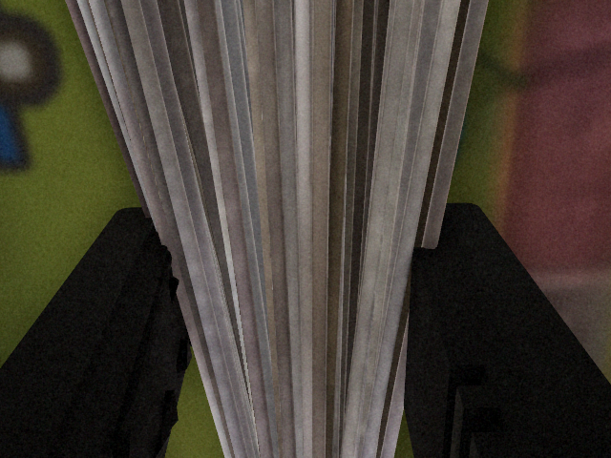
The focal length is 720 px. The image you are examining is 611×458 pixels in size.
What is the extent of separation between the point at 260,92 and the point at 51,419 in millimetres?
25

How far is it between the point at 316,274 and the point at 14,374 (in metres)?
0.023

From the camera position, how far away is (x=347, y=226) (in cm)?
5.8

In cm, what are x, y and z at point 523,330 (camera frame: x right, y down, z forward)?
(1.4, 0.7, 4.7)

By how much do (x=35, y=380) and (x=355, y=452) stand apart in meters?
0.033

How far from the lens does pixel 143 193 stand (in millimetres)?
61

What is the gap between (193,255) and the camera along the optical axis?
0.185ft

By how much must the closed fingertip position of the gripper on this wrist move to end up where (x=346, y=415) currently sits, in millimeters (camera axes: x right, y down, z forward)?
(4, 11, -6)

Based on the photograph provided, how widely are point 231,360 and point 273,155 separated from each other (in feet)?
0.070

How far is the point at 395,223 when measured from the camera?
0.188ft

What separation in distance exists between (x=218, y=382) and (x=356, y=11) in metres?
0.033

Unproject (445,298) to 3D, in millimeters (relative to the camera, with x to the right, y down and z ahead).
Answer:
(10, 5, 51)

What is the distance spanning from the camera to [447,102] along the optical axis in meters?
0.054

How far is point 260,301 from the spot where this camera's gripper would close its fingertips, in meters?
0.010

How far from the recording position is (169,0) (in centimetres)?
5.2

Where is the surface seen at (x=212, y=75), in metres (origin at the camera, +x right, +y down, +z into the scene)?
(-0.006, -0.010, 0.048)

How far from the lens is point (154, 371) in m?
0.053

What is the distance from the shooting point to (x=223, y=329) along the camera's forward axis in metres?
0.062

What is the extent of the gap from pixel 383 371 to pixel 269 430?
0.012 metres

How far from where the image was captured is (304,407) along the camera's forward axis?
0.062 m
